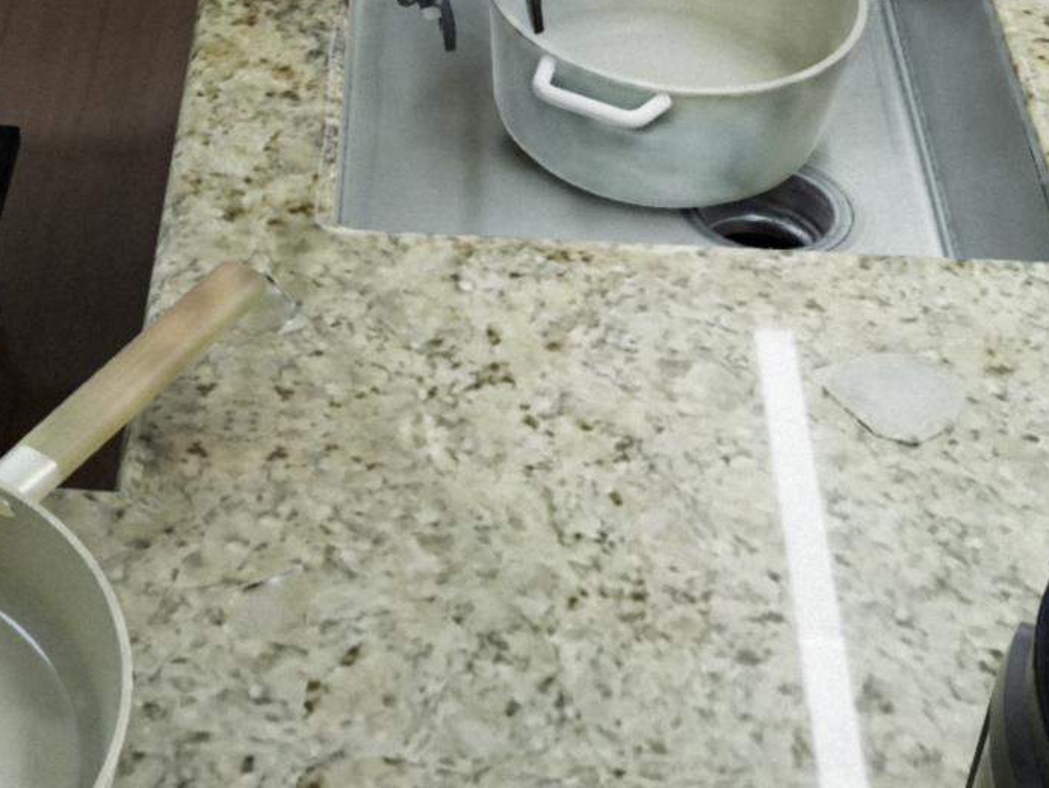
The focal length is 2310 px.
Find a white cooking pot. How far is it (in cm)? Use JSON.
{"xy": [764, 8], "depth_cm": 161.2}
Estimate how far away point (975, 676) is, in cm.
97.7
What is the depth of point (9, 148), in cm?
233.2
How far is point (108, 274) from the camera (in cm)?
257.4
